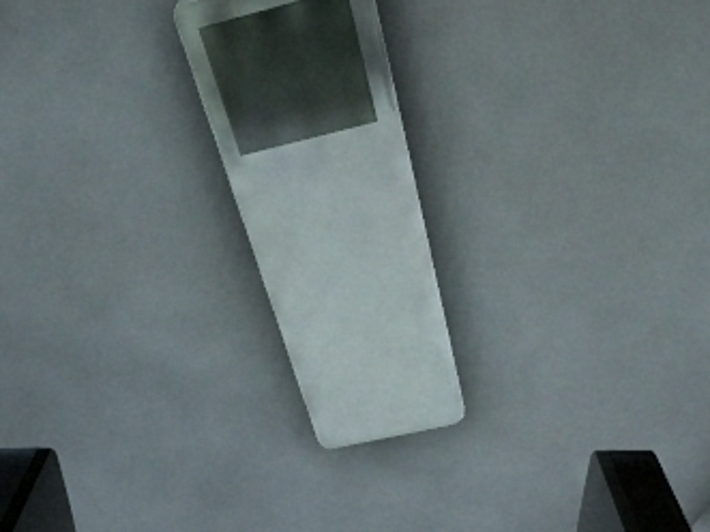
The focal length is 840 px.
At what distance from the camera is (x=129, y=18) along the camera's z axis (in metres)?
0.197

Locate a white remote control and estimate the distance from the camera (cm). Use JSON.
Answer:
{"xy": [290, 153], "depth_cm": 19.1}

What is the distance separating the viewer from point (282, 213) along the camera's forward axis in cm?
19.8

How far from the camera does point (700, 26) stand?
0.652ft

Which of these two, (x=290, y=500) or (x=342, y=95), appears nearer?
(x=342, y=95)

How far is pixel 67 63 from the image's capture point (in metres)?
0.201

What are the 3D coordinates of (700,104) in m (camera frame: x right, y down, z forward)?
(0.082, -0.038, 0.206)

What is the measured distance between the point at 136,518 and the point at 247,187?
0.418 feet

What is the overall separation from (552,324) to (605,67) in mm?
69

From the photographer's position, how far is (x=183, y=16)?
7.05 inches

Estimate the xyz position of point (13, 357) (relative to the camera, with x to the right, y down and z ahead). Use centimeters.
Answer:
(-9.7, 2.6, 23.5)

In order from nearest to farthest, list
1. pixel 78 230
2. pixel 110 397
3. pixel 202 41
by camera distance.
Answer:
1. pixel 202 41
2. pixel 78 230
3. pixel 110 397

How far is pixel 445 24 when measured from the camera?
198 millimetres

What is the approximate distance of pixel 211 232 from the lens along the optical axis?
21.9cm

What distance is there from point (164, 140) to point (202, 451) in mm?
96

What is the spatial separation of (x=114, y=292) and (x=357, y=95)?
0.290 feet

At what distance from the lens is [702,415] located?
0.805ft

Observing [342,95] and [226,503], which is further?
[226,503]
